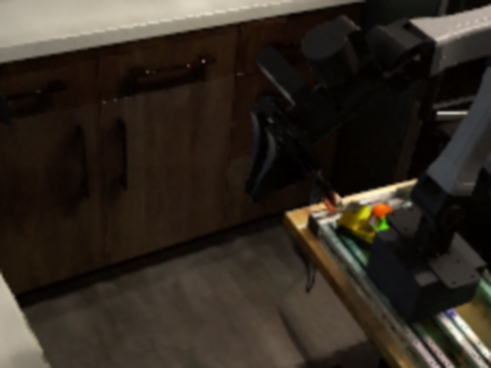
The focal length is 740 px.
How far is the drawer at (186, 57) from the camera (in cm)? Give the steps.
Real size ≈ 37.5 cm
Endpoints: (97, 74), (236, 48)
Size in the image = √((236 − 97)² + (74 − 48)²) = 141 px
Depth = focal length × real size / size in the image = 740 × 37.5 / 141 = 196.8 cm
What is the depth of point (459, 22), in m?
0.96
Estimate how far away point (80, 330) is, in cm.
211.2
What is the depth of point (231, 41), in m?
1.95
